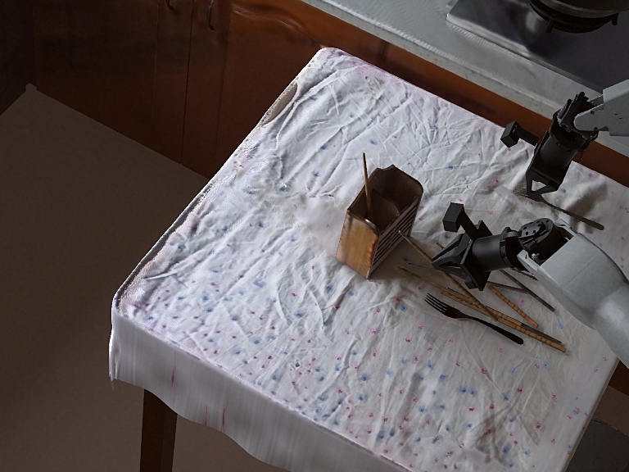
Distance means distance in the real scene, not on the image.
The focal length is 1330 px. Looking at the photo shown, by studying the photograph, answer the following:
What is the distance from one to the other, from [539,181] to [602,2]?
18.46 inches

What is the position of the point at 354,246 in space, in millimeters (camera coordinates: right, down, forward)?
(70, 18, 2364)

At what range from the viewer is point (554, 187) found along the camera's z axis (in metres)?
2.472

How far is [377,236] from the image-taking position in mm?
2306

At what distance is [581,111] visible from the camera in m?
2.350

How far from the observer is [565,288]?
202.3cm

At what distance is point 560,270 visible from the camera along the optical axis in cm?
204.5

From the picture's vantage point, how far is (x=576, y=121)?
233.9 centimetres

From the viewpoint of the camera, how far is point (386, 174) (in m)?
2.370

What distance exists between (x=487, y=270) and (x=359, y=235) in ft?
0.862

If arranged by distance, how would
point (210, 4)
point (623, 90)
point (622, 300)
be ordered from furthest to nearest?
point (210, 4) → point (623, 90) → point (622, 300)

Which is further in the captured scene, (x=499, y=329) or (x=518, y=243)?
(x=499, y=329)

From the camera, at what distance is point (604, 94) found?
2347 millimetres

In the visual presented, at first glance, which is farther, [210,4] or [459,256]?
[210,4]

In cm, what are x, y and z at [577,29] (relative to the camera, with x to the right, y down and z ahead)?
(55.0, -43.2, 278.7)

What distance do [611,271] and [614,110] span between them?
41.7 cm

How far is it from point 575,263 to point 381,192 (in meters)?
0.480
